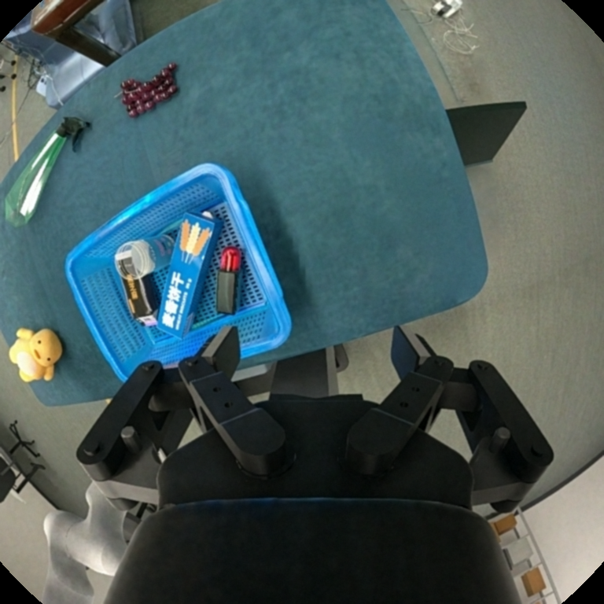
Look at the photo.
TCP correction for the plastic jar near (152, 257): Left: 23.3 centimetres, up: 1.7 centimetres.
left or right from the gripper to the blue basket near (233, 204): Left.
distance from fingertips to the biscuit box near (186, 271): 31.4 centimetres.
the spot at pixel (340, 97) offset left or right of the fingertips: Right: 4.1 centimetres.
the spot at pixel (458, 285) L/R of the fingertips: Right.
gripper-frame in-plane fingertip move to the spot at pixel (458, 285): Right: 26.0 centimetres, down: 4.2 centimetres.
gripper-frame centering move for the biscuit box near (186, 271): Left: 19.6 centimetres, down: 1.4 centimetres.
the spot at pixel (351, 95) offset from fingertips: Right: 5.8 centimetres, up: 26.7 centimetres, forward: 29.1 centimetres.
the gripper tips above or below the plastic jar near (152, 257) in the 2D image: Below.
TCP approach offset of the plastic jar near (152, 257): 20.6 centimetres.
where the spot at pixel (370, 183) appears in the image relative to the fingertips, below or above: Above.
